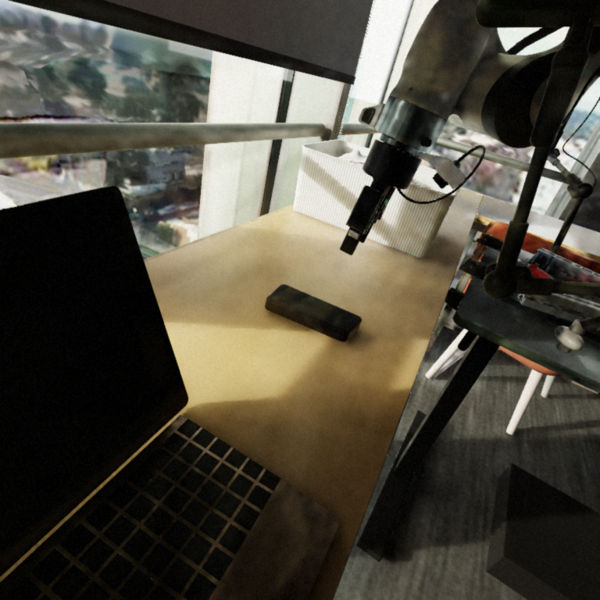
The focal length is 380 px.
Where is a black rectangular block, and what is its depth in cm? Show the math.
Position in the image: (283, 303)
Edges: (270, 294), (355, 331)
Span in the image = sqrt((355 - 270)^2 + (331 - 294)^2) = 93 px
Actual span ≈ 13.9 cm
Distance from the camera = focal length * actual span / span in the image = 380 * 13.9 / 93 = 56.8 cm
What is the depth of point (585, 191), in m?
1.00
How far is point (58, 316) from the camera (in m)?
0.28
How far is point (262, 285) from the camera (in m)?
0.63
